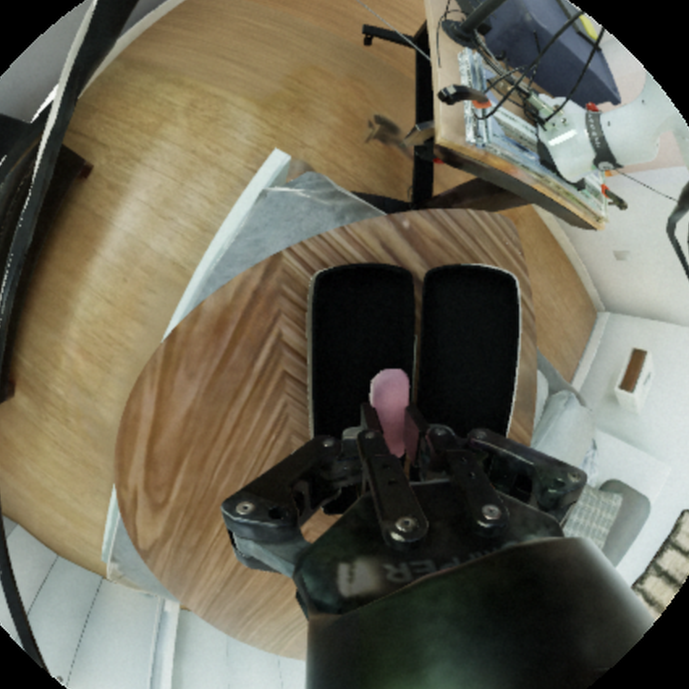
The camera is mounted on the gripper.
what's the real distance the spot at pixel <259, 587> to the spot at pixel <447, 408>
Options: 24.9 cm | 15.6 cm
24.9 cm
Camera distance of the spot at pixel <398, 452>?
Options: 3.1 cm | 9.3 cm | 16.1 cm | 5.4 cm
16.1 cm
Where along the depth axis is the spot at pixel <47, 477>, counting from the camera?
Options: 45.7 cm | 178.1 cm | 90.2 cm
90.2 cm
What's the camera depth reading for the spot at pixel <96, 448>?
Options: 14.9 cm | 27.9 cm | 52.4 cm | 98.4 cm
98.4 cm
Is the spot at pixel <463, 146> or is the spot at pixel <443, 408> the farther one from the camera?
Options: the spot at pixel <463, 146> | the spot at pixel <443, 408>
the spot at pixel <463, 146>
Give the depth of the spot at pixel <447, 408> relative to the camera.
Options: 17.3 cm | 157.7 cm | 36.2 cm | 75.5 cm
17.3 cm
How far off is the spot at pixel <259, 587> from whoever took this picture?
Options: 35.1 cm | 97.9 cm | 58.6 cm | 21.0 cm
21.0 cm
